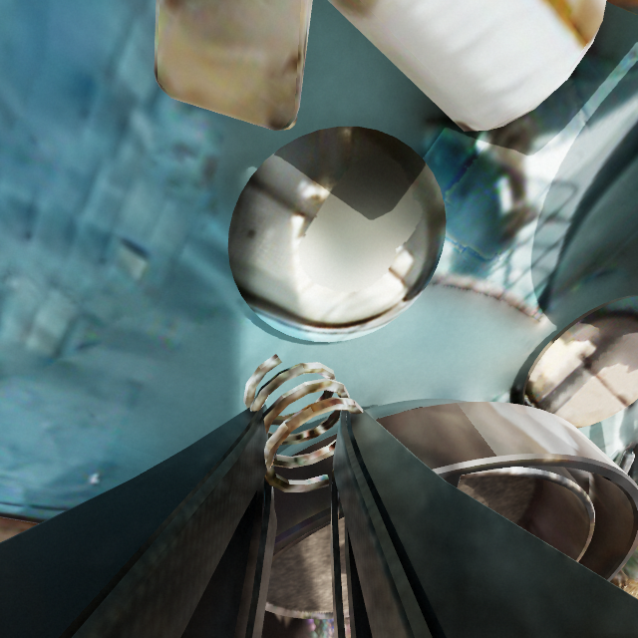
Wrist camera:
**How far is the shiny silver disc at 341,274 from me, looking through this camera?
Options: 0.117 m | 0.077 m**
0.117 m

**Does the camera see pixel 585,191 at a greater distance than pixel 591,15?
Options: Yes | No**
Yes

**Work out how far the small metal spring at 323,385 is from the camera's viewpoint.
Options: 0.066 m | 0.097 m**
0.066 m

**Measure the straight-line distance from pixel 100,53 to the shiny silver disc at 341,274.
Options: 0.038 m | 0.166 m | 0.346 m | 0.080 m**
0.080 m

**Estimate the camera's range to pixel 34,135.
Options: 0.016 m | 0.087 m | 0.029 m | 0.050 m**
0.087 m

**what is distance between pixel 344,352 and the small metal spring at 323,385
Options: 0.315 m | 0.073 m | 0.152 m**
0.073 m

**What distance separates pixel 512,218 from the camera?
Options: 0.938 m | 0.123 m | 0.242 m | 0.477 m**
0.123 m

